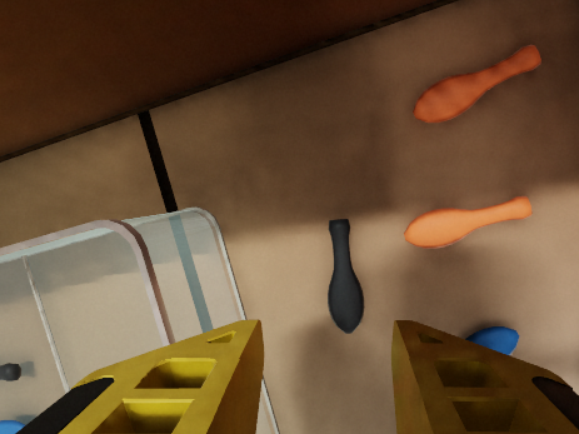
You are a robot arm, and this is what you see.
The depth of the surface at (171, 56) is 134 mm.
In the comparison between the surface at (258, 116) and the surface at (155, 29), the closer to the camera is the surface at (155, 29).
In this image, the depth of the orange balloon at (444, 95) is roughly 134 mm.
The estimated depth of the black balloon at (339, 294) from the camera is 154 mm.
Checking the surface at (101, 210) against the surface at (239, 55), the farther from the camera turns out to be the surface at (101, 210).
The camera sees the surface at (482, 29) at a depth of 132 mm.
From the black balloon at (339, 294) to the orange balloon at (444, 95) it is 88 mm.
The distance separating the surface at (155, 29) and the surface at (449, 288) is roughly 137 mm.
